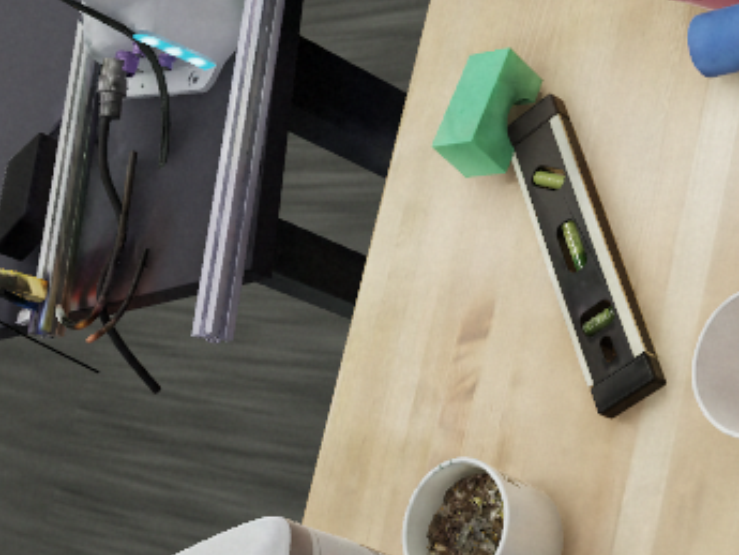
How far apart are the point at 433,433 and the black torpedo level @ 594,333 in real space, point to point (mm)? 140
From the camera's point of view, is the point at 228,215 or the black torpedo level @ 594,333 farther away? point at 228,215
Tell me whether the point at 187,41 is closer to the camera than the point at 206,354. Yes.
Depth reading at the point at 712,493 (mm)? 883
